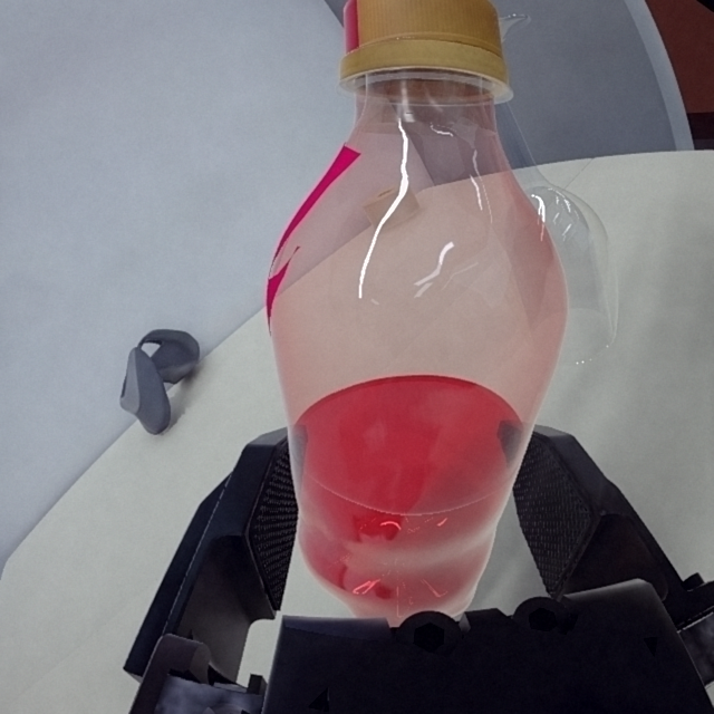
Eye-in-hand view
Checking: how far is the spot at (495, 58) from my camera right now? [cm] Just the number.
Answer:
4.2
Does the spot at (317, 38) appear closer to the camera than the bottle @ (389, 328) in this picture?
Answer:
No.
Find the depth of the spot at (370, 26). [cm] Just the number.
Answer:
4.2
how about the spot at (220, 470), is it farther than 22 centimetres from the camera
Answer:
Yes.
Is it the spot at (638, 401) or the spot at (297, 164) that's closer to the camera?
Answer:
spot at (638, 401)
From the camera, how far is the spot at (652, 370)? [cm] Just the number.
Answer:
14.8
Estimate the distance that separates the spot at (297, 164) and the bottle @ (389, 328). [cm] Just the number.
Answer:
68.5
